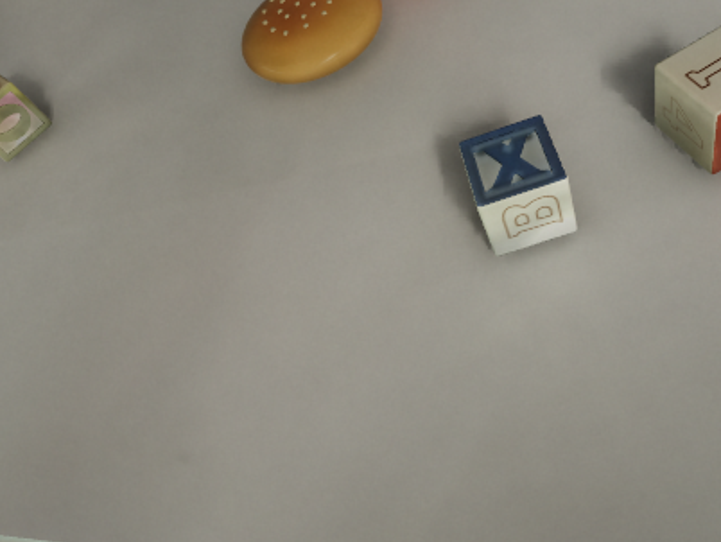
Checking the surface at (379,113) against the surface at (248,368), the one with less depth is the surface at (248,368).
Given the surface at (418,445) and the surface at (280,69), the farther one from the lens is the surface at (280,69).
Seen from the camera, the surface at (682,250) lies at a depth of 0.21 m.
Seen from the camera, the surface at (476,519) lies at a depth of 0.19 m.
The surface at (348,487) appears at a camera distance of 0.21 m.
